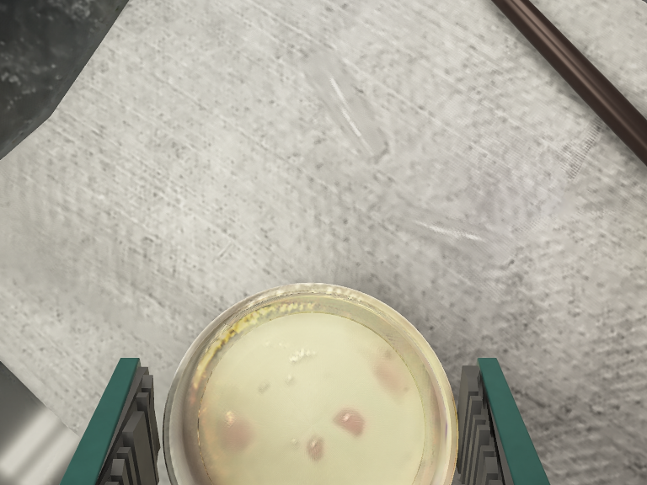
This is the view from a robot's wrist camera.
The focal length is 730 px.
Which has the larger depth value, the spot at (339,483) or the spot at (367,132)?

The spot at (367,132).

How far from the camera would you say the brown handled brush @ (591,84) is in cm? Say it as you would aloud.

Twenty centimetres.

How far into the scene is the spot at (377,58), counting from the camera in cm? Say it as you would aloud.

Twenty-one centimetres.

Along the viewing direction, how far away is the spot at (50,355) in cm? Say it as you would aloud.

Twenty centimetres.

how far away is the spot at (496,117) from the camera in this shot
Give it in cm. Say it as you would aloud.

Twenty-one centimetres.

